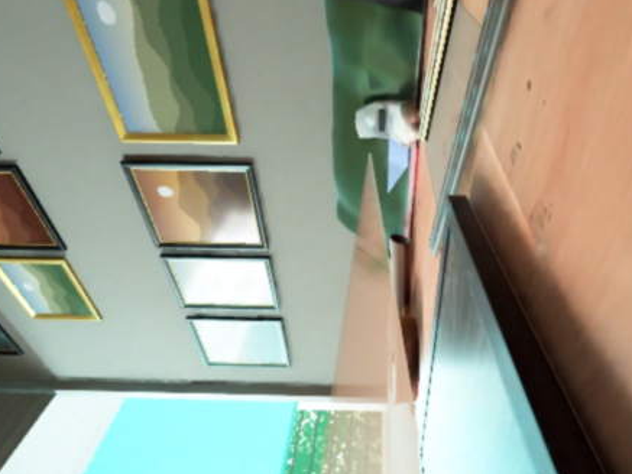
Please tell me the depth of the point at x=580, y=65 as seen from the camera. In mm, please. About 145mm.
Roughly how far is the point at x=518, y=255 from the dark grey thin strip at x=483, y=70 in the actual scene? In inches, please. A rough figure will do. Around 5in.
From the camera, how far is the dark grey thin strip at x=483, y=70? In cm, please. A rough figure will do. 26cm, roughly.
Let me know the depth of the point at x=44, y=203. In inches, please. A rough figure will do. That's 63in.
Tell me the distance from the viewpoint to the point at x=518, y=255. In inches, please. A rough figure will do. The point at x=518, y=255 sits about 8in away.
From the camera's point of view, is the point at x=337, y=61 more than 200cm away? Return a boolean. false
